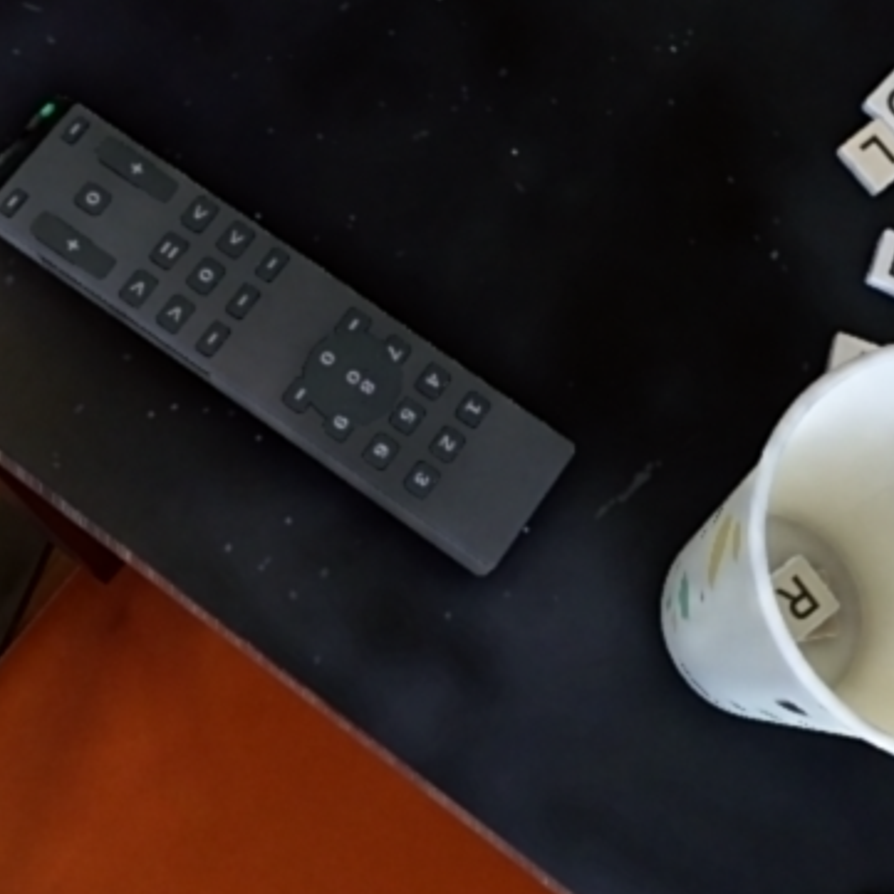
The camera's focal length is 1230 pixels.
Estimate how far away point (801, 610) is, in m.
0.342
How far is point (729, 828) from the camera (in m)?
0.345
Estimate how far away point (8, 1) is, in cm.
35.4
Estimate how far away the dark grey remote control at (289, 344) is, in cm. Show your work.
Real span ≈ 17.2 cm
Endpoints: (7, 147), (531, 514)
Span in the image = √((531 − 7)² + (514 − 147)²) = 640 px
Depth = focal length × real span / span in the image = 1230 × 17.2 / 640 = 33.1 cm
